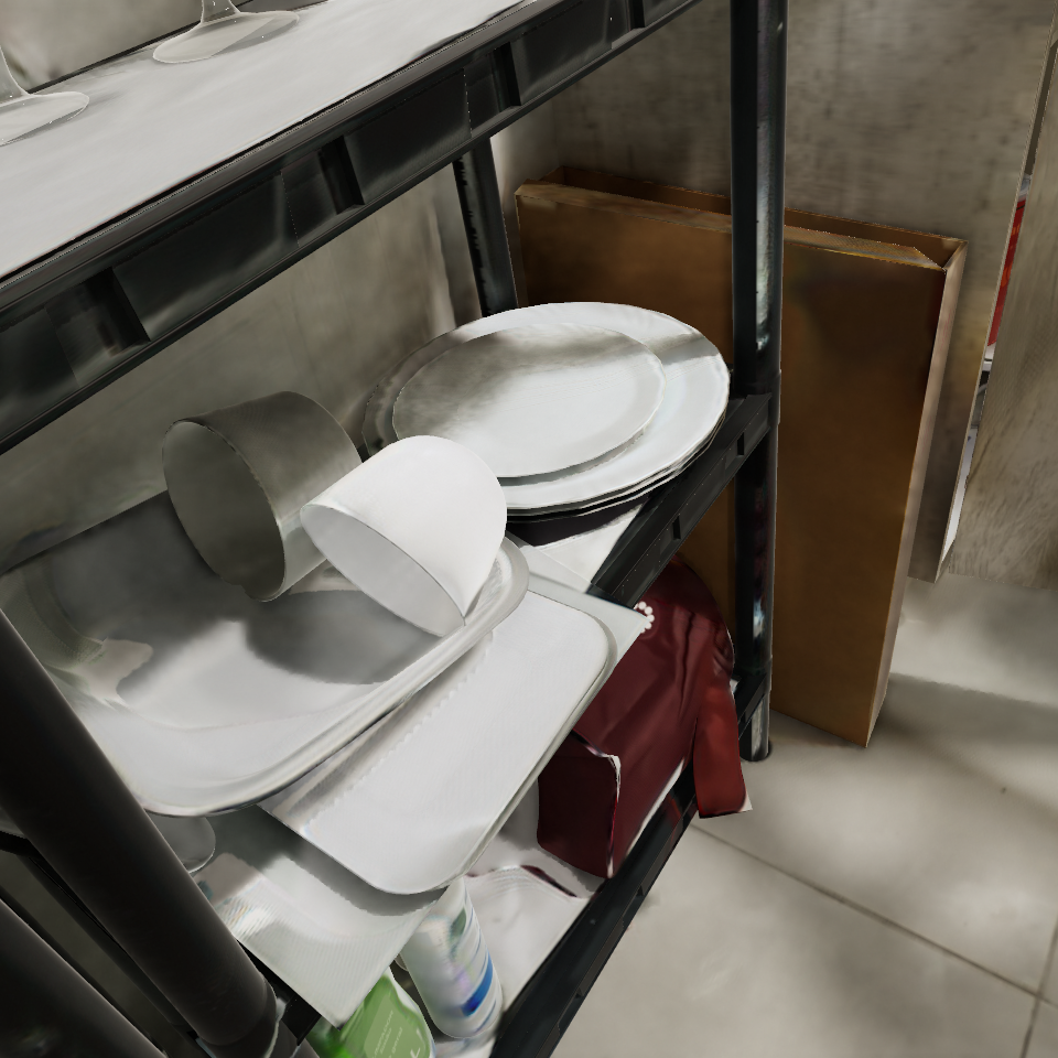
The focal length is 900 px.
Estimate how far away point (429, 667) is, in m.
0.449
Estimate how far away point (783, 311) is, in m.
0.742
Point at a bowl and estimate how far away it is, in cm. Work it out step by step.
Position in the image: (268, 444)
Endpoints: (217, 409), (320, 564)
Apparent size = √((320 - 217)² + (564 - 409)²) = 186 px
Actual size ≈ 10.8 cm
Depth = focal length · actual size / apparent size = 900 · 10.8 / 186 = 52.3 cm
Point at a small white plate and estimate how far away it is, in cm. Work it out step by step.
Position in the image: (529, 374)
Endpoints: (392, 422), (666, 377)
Apparent size = √((666 - 392)² + (422 - 377)²) = 278 px
Actual size ≈ 20.8 cm
Depth = focal length · actual size / apparent size = 900 · 20.8 / 278 = 67.3 cm
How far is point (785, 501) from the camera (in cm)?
85.8
